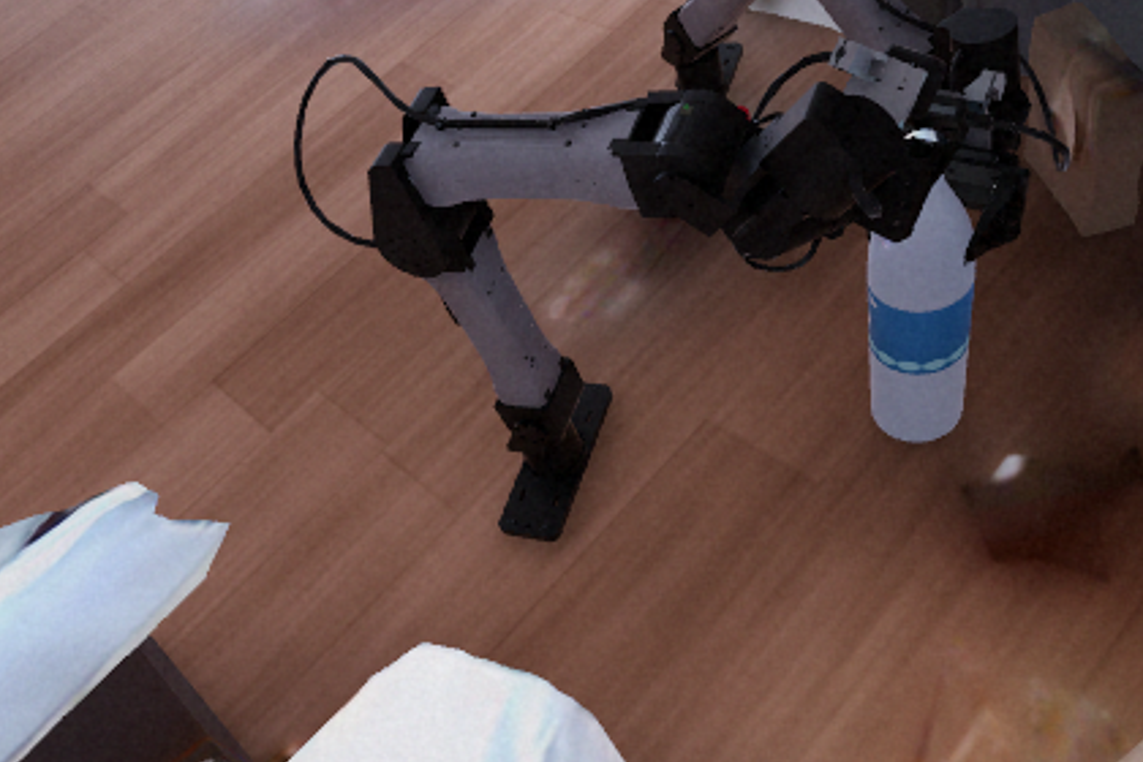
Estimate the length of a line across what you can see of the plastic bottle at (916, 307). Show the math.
Real size ≈ 8.8 cm
Endpoints: (868, 307), (970, 307)
Size in pixels = 970 - 868 = 102 px
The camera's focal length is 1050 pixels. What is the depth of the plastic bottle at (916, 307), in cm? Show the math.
Depth = focal length · real size / size in pixels = 1050 · 8.8 / 102 = 90.6 cm
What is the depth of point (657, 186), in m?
0.702
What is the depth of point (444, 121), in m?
0.777
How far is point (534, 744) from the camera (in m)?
0.657
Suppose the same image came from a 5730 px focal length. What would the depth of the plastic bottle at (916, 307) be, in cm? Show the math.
Depth = focal length · real size / size in pixels = 5730 · 8.8 / 102 = 494.4 cm
